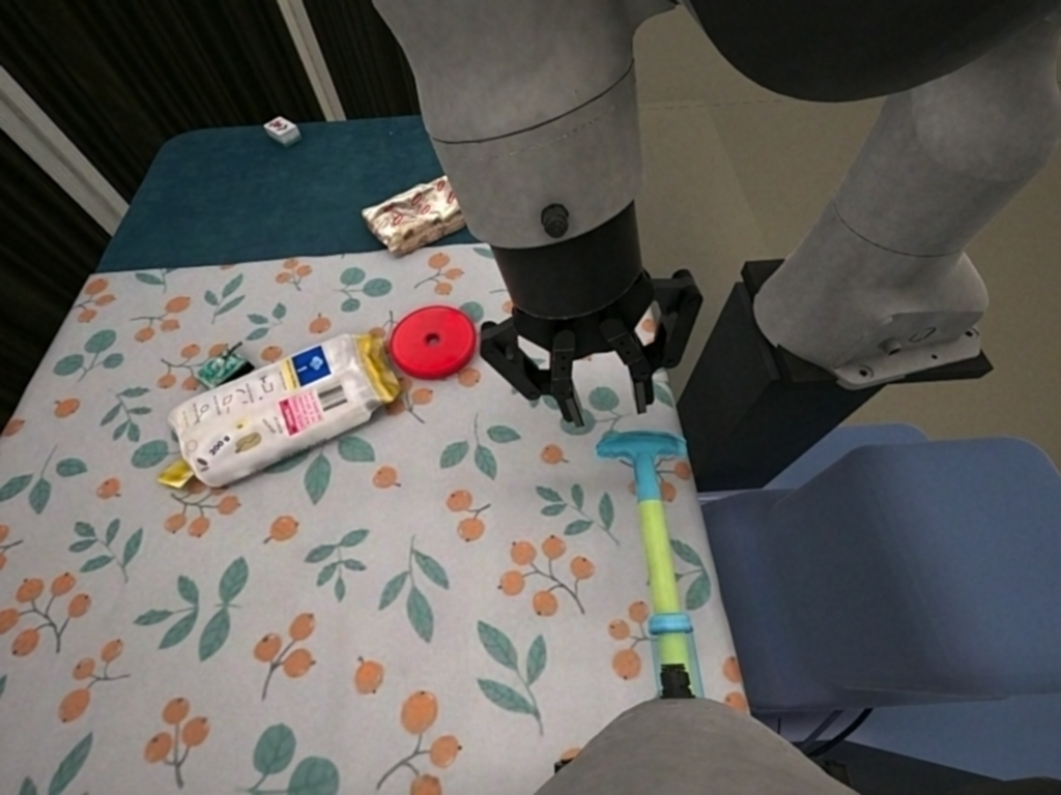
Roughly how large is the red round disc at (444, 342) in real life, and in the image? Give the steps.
Real span ≈ 9.9 cm
Opposite edges: (389, 342), (477, 342)
Span in pixels = 477 - 389 = 88 px
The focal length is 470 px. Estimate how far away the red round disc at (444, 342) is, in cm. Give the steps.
Distance = focal length × real span / span in pixels = 470 × 9.9 / 88 = 52.9 cm
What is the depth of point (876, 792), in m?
0.401
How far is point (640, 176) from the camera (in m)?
0.201
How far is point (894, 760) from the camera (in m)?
0.508
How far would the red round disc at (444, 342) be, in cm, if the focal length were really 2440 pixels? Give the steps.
Distance = focal length × real span / span in pixels = 2440 × 9.9 / 88 = 274.5 cm
